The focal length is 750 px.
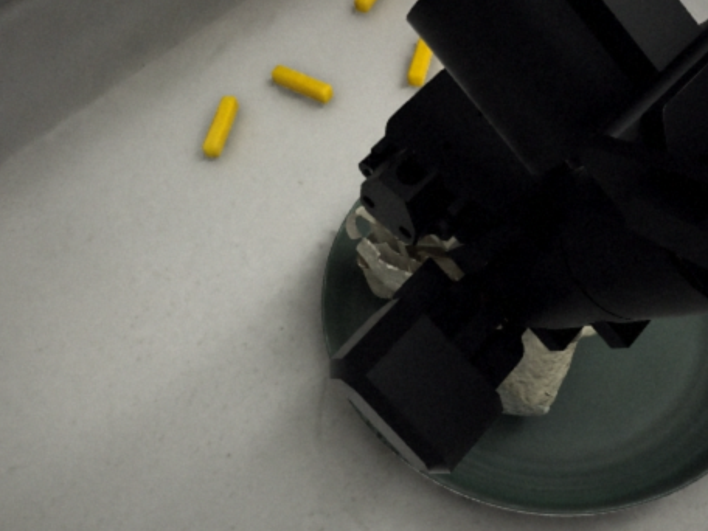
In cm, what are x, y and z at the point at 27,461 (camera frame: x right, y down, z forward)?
(-19.4, 11.6, 45.0)

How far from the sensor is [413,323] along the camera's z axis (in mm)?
286

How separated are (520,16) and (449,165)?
0.087m

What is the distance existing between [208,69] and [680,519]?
0.461 meters

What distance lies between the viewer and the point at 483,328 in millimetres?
300

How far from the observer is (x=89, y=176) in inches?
22.24

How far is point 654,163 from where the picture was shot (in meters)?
0.166

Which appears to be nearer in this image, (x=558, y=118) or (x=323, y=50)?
(x=558, y=118)

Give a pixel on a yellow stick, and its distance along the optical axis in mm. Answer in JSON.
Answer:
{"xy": [288, 78], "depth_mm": 569}

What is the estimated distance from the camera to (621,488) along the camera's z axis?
0.375 meters

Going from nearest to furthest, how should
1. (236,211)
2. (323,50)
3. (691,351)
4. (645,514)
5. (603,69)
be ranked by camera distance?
(603,69)
(645,514)
(691,351)
(236,211)
(323,50)

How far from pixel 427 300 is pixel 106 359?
0.248 m

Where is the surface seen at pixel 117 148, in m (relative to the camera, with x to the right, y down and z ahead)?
(-0.181, -0.090, 0.576)

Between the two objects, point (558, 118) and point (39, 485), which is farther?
point (39, 485)

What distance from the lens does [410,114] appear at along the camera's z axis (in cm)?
28.3

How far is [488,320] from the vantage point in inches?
11.87

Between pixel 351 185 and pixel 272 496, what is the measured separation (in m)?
0.215

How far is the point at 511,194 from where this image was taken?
272mm
